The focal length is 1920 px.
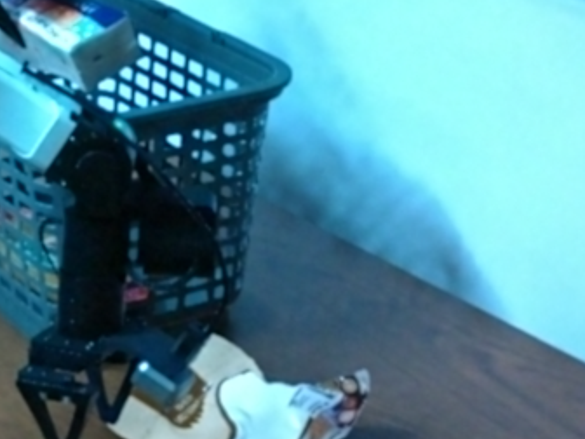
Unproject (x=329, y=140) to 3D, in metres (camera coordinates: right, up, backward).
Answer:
(0.042, 0.090, -2.204)

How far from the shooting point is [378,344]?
1977 millimetres

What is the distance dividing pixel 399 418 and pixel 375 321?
21.1 centimetres

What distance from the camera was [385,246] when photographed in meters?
2.17

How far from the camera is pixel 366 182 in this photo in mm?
2168

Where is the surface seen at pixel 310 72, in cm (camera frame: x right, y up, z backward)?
(2.1, 16.8, -220.4)

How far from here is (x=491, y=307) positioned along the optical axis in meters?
2.05

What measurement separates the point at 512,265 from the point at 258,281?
0.28 metres

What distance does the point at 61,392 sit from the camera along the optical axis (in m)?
1.56

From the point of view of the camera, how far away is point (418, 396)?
187.5 cm

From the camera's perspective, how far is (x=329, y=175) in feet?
7.28

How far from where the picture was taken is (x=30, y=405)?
1577mm

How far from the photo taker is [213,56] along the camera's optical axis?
6.588 ft

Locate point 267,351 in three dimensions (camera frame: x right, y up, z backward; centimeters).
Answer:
(-2.6, -13.3, -195.5)
